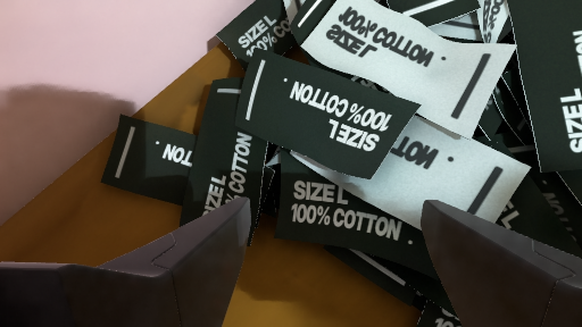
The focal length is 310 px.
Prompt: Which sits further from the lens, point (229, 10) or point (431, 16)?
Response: Point (229, 10)

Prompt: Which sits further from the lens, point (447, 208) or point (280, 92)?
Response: Point (280, 92)

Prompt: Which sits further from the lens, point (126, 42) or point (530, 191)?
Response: Point (126, 42)

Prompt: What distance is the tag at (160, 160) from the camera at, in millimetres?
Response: 188 millimeters

